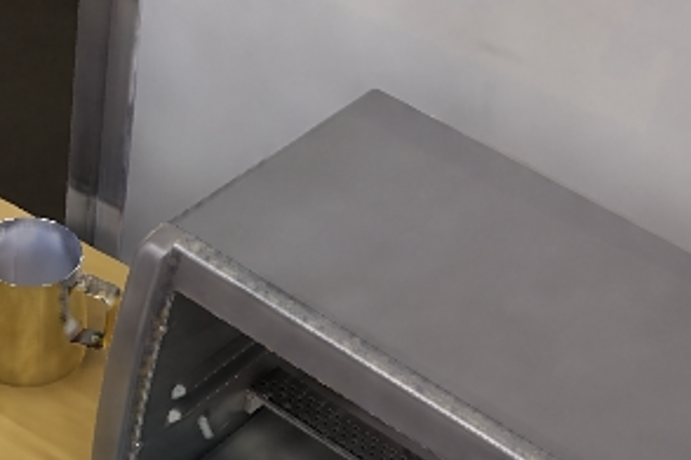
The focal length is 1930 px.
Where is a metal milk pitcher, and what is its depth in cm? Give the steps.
Pixel: (34, 339)
Opposite edges: (43, 218), (43, 384)
Apparent span = 384 - 218 = 166 px
Physical span ~ 10.7 cm
Depth = focal length * physical span / apparent span = 1930 * 10.7 / 166 = 124.4 cm
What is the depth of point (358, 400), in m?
0.933
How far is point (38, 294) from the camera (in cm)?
120.2
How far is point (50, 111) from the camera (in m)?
2.728
